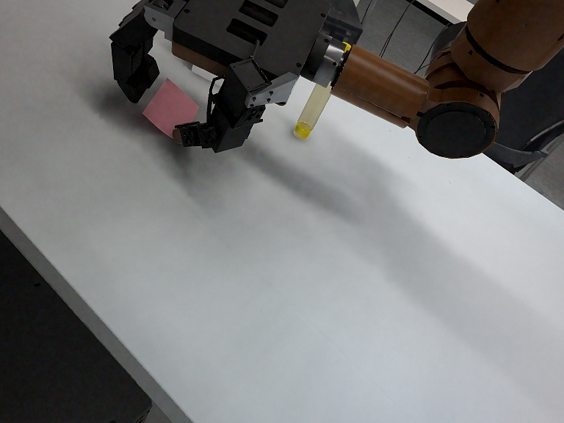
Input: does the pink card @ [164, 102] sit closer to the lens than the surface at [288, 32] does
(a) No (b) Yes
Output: (a)
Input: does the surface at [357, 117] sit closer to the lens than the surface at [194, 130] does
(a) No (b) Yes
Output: (a)
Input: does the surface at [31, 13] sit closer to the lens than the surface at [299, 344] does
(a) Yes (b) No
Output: (b)
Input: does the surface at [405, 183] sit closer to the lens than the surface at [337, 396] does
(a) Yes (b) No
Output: (b)
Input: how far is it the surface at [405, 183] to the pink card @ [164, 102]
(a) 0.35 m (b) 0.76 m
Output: (a)
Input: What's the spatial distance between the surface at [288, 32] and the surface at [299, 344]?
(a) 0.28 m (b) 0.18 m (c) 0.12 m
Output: (a)
